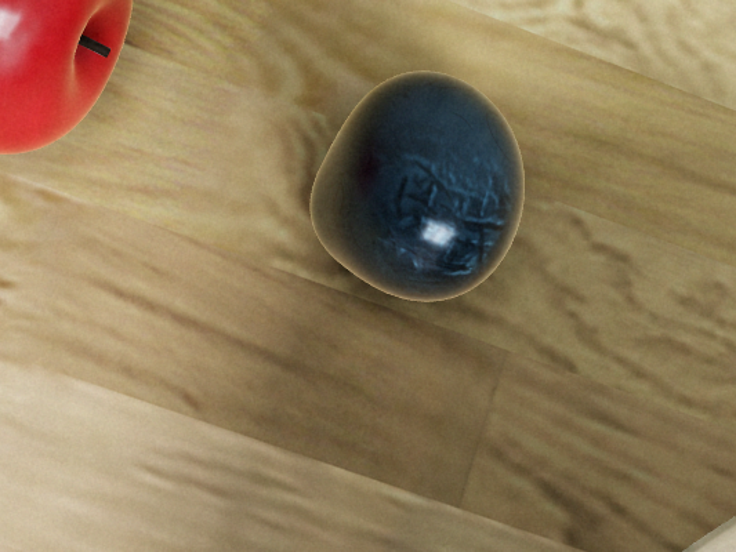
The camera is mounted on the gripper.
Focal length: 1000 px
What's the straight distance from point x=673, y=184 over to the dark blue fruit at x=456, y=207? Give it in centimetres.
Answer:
It's about 10.8 centimetres.
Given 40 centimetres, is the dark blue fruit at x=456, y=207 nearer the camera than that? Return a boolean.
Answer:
True
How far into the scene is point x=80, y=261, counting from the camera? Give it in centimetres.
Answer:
Roughly 29.6 centimetres from the viewpoint.
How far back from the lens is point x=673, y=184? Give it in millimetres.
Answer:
About 325 millimetres from the camera.
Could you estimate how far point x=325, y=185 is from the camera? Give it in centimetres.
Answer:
27.4 centimetres.
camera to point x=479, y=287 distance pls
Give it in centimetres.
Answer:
31.2 centimetres from the camera.
